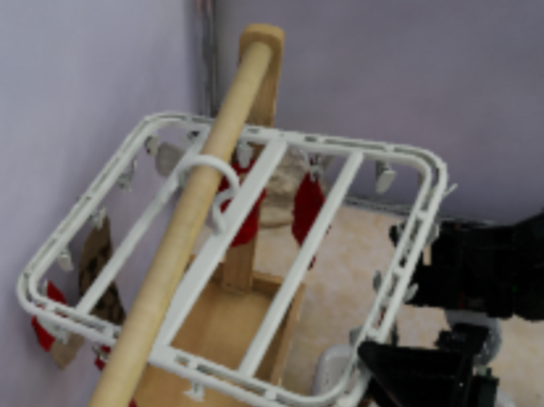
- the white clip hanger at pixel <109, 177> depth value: 77.7 centimeters
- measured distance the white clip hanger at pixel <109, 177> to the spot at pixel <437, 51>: 59.1 centimeters
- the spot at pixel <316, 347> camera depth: 113.9 centimeters
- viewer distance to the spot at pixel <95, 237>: 81.3 centimeters
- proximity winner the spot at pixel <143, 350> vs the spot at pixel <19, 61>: the spot at pixel <143, 350>
